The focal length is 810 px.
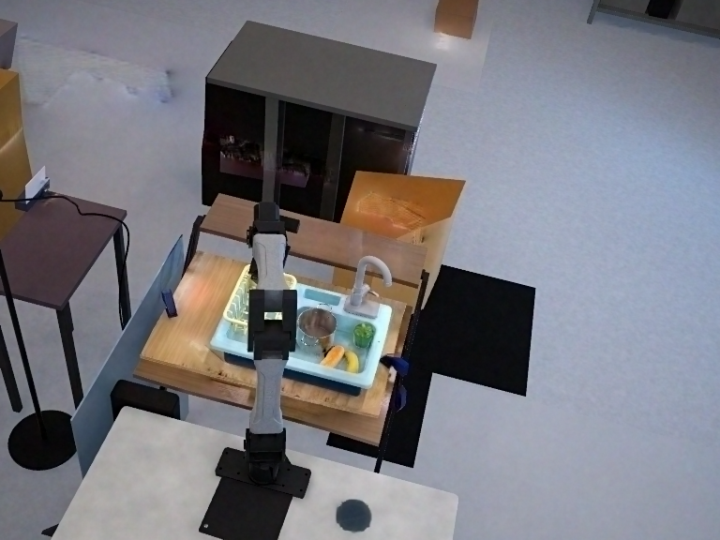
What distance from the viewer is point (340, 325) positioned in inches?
78.18

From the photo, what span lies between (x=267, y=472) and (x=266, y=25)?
6.595 feet

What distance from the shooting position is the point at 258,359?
1540mm

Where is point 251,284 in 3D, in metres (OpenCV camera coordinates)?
(-0.261, 0.035, 1.955)

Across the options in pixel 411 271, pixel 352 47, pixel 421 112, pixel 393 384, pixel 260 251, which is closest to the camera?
pixel 260 251

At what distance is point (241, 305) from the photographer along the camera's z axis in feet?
6.429

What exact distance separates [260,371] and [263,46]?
1813 mm

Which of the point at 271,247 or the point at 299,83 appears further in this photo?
the point at 299,83

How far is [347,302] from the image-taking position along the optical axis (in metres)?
1.981

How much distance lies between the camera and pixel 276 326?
1.529 metres

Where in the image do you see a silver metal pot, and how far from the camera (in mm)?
[321, 330], 1988 mm

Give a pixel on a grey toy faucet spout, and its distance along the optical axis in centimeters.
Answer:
[356,290], 194.0 centimeters

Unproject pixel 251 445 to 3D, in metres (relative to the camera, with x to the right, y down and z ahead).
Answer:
(-0.222, 0.360, 1.658)

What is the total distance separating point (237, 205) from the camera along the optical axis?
2.199 metres

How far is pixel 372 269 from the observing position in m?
2.091

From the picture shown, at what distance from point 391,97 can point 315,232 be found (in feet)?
3.082

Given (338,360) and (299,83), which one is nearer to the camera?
(338,360)

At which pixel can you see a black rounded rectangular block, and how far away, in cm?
[161, 398], 183.8 cm

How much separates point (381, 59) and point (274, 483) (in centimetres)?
186.7

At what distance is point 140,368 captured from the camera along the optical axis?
188.5 cm

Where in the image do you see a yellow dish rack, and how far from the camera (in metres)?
(231, 300), 1.865 metres
